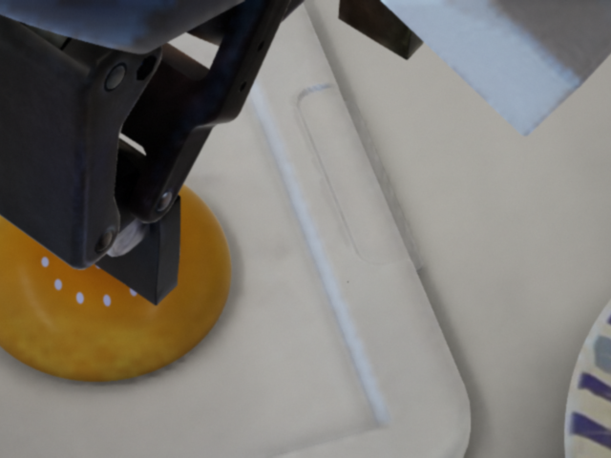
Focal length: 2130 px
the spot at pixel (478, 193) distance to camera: 0.61 meters
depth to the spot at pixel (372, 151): 0.62 meters
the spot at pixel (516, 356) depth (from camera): 0.58 meters
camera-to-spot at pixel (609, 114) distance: 0.63 meters
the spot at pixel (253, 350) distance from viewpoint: 0.57 meters
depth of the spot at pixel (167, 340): 0.57 meters
